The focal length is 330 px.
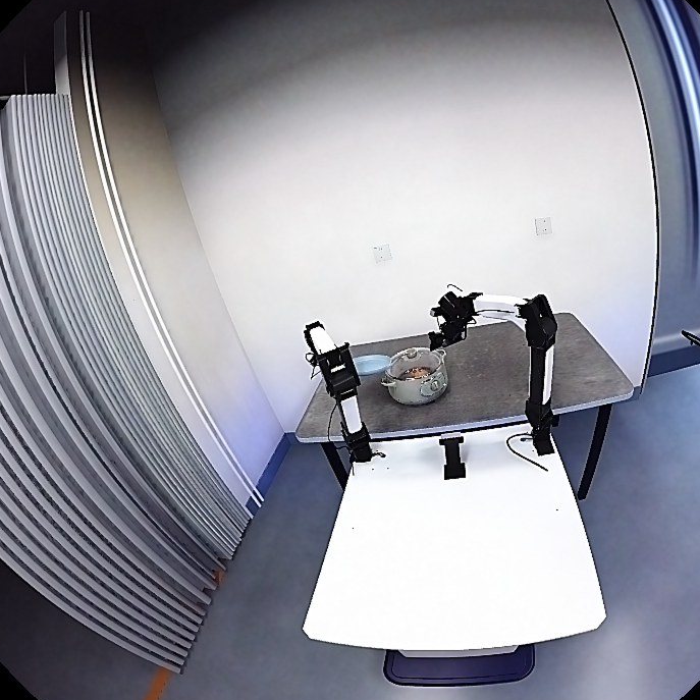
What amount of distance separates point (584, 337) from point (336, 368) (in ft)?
4.015

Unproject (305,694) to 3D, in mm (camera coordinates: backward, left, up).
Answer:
(-832, 204, -1459)

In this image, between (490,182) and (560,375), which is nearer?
(560,375)

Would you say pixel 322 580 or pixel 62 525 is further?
pixel 62 525

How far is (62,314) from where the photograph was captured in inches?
36.56

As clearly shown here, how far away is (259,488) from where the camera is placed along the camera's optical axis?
1990 mm

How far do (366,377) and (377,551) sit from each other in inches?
36.18

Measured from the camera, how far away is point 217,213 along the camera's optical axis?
1683 millimetres

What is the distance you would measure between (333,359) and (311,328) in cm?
19.7

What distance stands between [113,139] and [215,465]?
6.098ft

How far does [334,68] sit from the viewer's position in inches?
46.68

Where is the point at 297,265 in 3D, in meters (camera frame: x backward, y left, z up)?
(-1.751, 0.293, 0.464)

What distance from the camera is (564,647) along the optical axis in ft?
2.328

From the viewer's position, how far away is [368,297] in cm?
175.8

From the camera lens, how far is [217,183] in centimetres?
159.4

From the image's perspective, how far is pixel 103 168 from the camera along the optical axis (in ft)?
3.589

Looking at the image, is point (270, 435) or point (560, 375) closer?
point (560, 375)
